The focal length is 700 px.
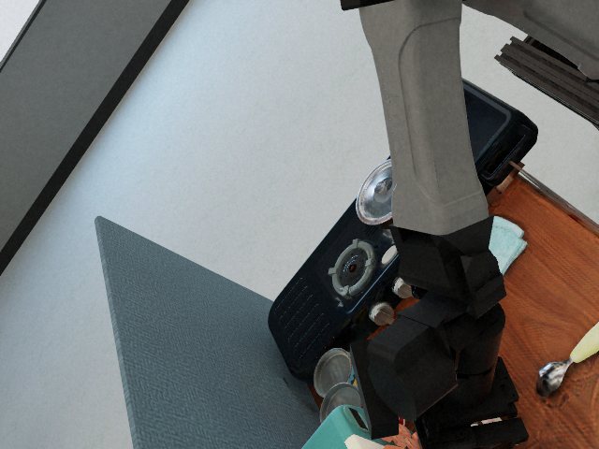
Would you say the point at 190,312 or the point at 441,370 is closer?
the point at 441,370

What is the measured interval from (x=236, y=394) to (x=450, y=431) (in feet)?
1.021

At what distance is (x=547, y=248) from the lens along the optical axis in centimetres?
80.1

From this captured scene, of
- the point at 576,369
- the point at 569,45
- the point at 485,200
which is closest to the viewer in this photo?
the point at 485,200

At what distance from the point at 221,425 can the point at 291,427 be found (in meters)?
0.135

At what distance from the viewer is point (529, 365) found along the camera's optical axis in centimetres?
75.1

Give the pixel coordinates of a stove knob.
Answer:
[382,315]

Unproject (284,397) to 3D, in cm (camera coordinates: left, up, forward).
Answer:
(2.1, -23.5, 95.5)

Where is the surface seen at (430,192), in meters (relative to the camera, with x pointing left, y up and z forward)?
(-0.100, 0.025, 0.540)

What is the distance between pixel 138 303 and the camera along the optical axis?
906 mm

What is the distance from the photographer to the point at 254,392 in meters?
0.909

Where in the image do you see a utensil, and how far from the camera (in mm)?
(556,373), 708 mm

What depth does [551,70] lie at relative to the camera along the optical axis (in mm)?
924

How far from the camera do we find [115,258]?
97.5 centimetres

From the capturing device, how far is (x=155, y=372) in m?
0.793

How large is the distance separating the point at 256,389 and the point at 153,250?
29.7 cm

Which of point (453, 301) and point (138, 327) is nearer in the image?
point (453, 301)

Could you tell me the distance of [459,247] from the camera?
549 millimetres

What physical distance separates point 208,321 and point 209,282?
5.38 inches
